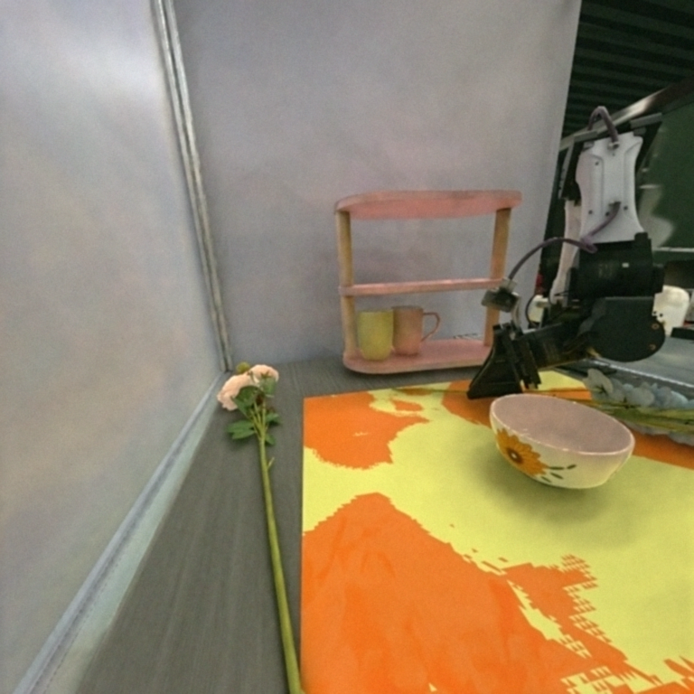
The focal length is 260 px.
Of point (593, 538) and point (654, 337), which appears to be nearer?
point (593, 538)

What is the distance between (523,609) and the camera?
0.562 ft

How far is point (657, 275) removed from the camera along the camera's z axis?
308 mm

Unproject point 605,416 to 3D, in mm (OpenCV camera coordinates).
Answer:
(268, 72, 271)

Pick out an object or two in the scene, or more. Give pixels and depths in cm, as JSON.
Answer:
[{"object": "bowl", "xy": [590, 442], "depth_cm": 28.2}, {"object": "pink tiered rack", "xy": [389, 204], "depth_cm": 50.0}, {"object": "rose stem", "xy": [241, 389], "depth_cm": 45.5}, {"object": "blue flower stem", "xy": [672, 420], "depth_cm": 32.0}, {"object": "pink mug", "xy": [403, 340], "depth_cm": 60.6}, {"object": "yellow-green cup", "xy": [370, 338], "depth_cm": 57.2}]

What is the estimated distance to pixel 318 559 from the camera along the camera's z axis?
0.682ft

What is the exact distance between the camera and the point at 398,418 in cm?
40.4

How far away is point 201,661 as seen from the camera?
15.6 cm

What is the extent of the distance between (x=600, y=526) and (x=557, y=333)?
22.8 centimetres

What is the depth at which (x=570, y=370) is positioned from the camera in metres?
0.553

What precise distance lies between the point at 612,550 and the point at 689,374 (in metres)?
0.564

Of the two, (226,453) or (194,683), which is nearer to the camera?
(194,683)

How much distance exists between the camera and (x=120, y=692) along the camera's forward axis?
0.478ft

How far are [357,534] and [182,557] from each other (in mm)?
146

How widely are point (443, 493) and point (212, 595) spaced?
0.210m

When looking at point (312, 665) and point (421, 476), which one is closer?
point (312, 665)

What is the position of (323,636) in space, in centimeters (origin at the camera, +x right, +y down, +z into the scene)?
(-1.5, 18.1, 16.3)

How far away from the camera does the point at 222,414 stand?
0.449 meters
